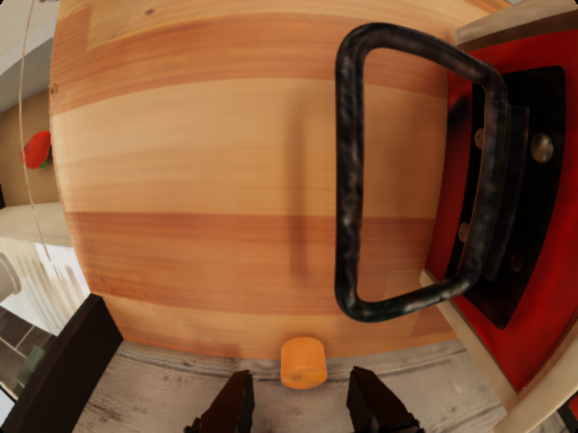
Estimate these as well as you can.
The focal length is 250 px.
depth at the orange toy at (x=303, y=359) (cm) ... 12.4
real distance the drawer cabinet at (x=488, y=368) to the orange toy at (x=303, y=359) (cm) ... 9.6
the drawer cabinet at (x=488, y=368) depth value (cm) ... 5.9
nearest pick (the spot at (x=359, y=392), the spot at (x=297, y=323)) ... spot at (x=359, y=392)
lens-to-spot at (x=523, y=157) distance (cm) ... 5.0
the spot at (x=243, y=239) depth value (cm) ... 11.8
